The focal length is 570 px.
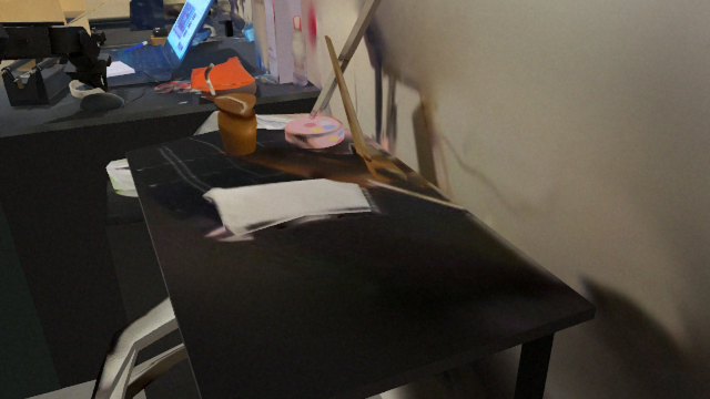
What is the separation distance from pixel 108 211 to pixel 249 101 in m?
0.440

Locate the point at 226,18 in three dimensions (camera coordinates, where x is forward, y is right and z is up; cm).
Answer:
(217.8, -48.8, 69.1)

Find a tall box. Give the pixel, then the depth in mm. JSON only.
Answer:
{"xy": [257, 38], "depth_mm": 1701}

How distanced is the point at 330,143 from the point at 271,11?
22.23 inches

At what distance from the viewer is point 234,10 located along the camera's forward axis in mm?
2280

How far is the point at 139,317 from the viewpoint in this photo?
36.96 inches

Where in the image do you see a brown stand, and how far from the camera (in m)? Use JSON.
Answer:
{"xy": [391, 172], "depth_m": 1.001}

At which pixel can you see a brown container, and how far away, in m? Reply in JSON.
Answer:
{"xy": [234, 120], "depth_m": 1.082}

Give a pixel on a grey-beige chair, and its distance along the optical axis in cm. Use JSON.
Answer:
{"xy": [115, 380], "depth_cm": 81.9}

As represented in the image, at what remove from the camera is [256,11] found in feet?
5.432

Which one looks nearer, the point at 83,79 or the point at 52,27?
the point at 52,27

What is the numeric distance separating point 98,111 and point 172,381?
26.97 inches

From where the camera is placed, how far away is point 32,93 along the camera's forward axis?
4.601 ft

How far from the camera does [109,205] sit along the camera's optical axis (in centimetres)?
128.2

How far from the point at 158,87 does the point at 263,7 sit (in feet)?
1.193

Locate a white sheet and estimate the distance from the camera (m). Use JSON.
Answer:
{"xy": [239, 203], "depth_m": 0.920}

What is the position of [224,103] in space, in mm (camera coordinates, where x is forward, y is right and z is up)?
(1069, -244, 180)

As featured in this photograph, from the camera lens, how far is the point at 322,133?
113.9 cm

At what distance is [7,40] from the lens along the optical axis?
3.807 feet

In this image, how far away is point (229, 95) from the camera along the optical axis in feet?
3.596

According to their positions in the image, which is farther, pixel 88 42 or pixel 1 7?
pixel 1 7

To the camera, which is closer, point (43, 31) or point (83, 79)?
point (43, 31)
